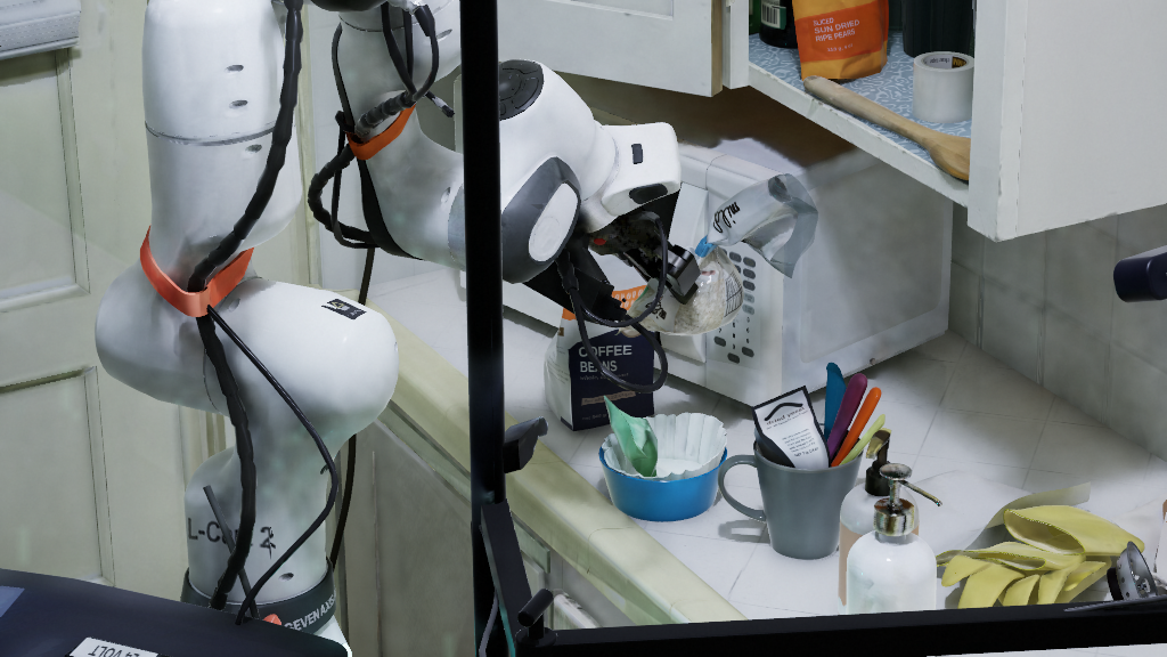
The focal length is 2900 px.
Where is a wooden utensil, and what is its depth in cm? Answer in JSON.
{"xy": [957, 161], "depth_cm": 250.1}
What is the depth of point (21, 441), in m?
3.242
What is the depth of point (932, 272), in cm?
298.5
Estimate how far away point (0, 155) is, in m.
3.108
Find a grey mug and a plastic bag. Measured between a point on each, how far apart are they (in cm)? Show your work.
Grey mug: pixel (810, 535), depth: about 260.4 cm
Plastic bag: pixel (789, 216), depth: about 263.4 cm
Difference in the image plane: about 28.8 cm
Depth difference = 263.4 - 260.4 = 3.0 cm
Straight-line distance = sqrt(difference in the image plane^2 + depth difference^2) = sqrt(28.8^2 + 3.0^2) = 29.0 cm
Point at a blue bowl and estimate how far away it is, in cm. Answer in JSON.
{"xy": [703, 491], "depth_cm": 268.7}
